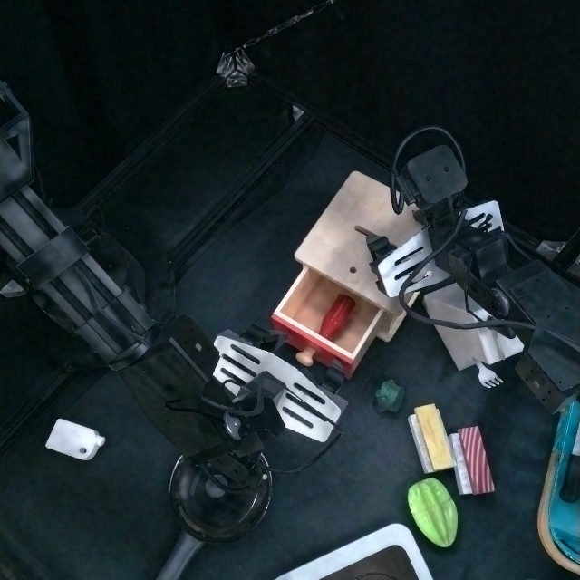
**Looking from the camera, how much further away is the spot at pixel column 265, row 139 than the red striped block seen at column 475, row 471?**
23.8 centimeters

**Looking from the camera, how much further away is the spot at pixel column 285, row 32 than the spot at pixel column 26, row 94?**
11.6 centimeters

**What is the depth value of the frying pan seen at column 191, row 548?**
63.2 centimeters

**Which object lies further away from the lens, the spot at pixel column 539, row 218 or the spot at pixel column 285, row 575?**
the spot at pixel column 539, row 218

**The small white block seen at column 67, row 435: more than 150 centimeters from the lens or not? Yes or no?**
no

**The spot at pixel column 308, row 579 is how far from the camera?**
61.4 centimeters

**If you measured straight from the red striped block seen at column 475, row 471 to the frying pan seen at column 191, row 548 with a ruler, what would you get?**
33.7 centimeters

